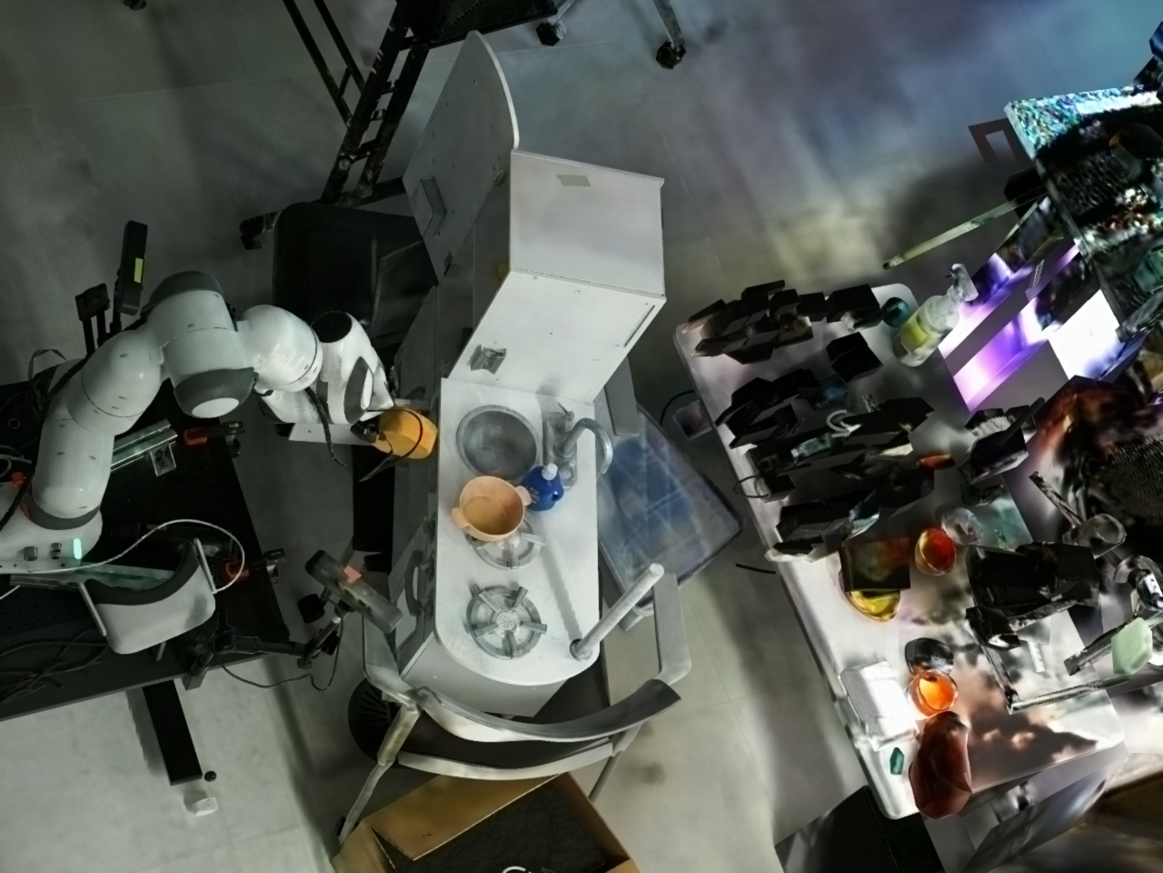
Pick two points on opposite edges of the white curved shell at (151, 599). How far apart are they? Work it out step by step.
Actual span ≈ 20.6 cm
Opposite edges: (95, 621), (211, 577)
Apparent span = √((211 − 95)² + (621 − 577)²) = 124 px
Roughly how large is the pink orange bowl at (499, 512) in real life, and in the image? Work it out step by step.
Actual span ≈ 12.0 cm
Opposite edges: (460, 492), (521, 523)
Apparent span = √((521 − 460)² + (523 − 492)²) = 68 px
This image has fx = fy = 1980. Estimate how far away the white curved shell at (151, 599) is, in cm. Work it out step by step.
Distance = focal length × actual span ÷ apparent span = 1980 × 20.6 ÷ 124 = 328.9 cm
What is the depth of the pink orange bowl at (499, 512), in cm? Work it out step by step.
Distance = focal length × actual span ÷ apparent span = 1980 × 12.0 ÷ 68 = 349.4 cm
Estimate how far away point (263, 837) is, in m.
4.055
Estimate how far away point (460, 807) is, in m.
3.829
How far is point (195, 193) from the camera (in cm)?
469.0
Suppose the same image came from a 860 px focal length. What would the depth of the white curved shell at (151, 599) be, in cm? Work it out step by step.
Distance = focal length × actual span ÷ apparent span = 860 × 20.6 ÷ 124 = 142.9 cm
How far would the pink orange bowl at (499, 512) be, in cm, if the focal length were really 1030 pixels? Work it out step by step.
Distance = focal length × actual span ÷ apparent span = 1030 × 12.0 ÷ 68 = 181.8 cm
